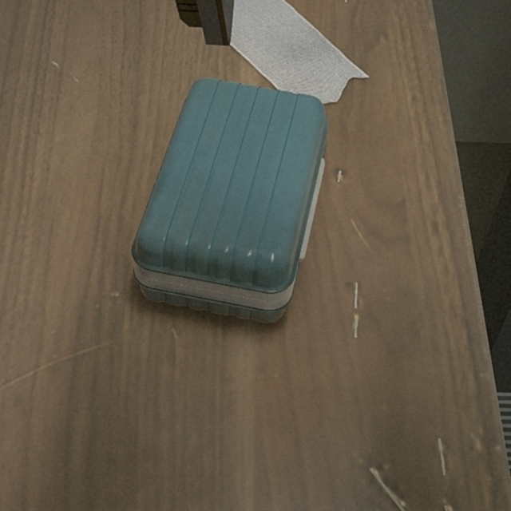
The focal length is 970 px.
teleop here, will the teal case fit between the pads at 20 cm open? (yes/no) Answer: Yes.
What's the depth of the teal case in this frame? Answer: Relative to the camera, the teal case sits at a depth of 42.9 cm.
